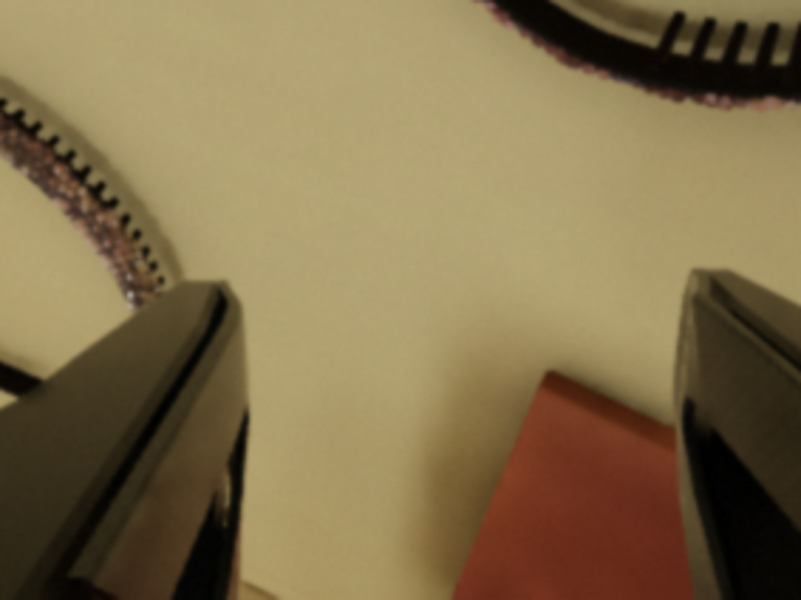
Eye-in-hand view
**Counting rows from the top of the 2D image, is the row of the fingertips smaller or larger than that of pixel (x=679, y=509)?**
Smaller

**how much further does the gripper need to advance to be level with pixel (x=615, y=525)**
Approx. 14.6 cm

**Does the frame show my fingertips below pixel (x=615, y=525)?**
No

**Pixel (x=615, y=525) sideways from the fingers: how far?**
Right by 4.8 cm

